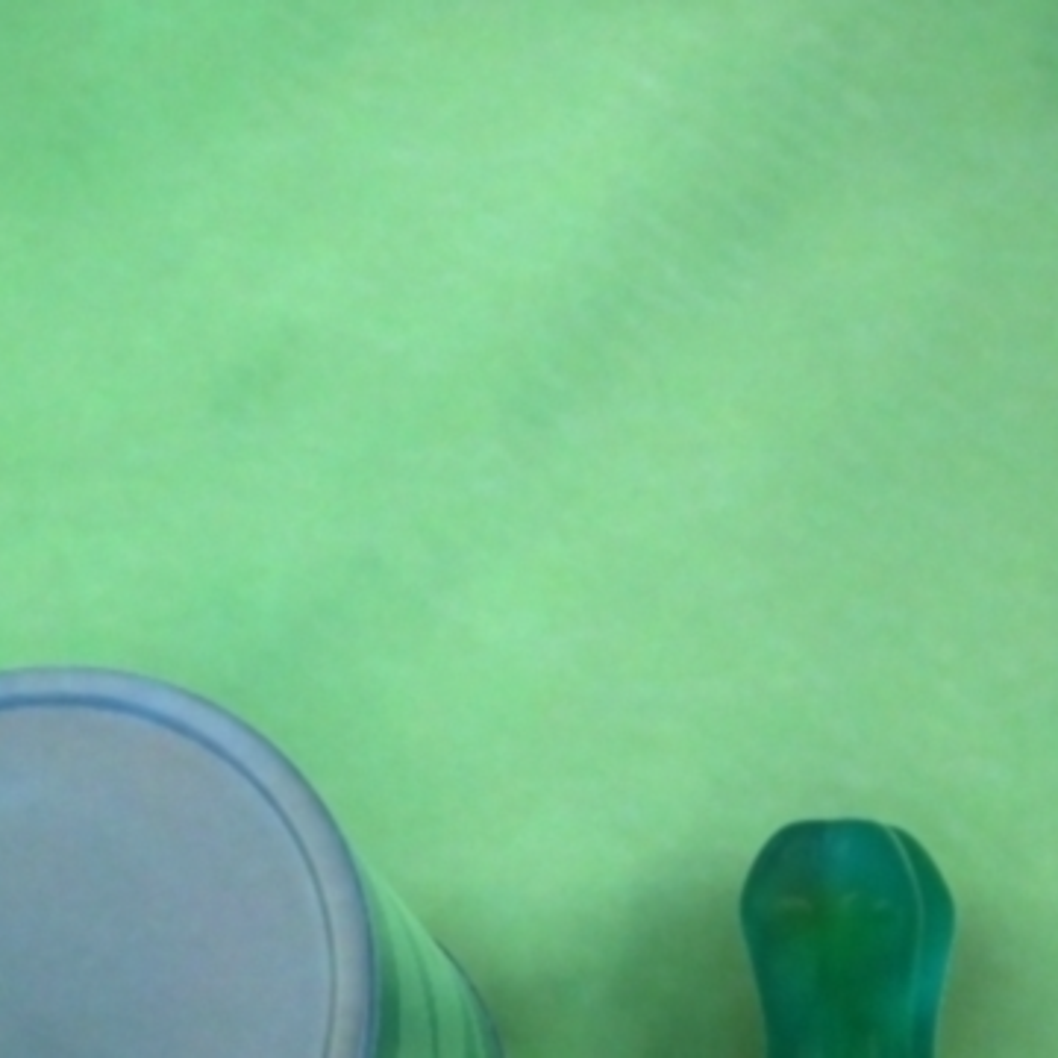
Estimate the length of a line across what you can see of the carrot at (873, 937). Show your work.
Physical size: about 1.7 cm
Edges: (744, 937), (955, 937)
Apparent size = 955 - 744 = 211 px
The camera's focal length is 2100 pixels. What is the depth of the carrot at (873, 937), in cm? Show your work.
Distance from the camera = focal length * physical size / apparent size = 2100 * 1.7 / 211 = 16.9 cm
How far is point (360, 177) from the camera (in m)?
0.220
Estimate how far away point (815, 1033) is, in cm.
16.0
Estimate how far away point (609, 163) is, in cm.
22.0
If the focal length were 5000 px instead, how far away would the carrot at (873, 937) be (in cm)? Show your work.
Distance from the camera = focal length * physical size / apparent size = 5000 * 1.7 / 211 = 40.3 cm
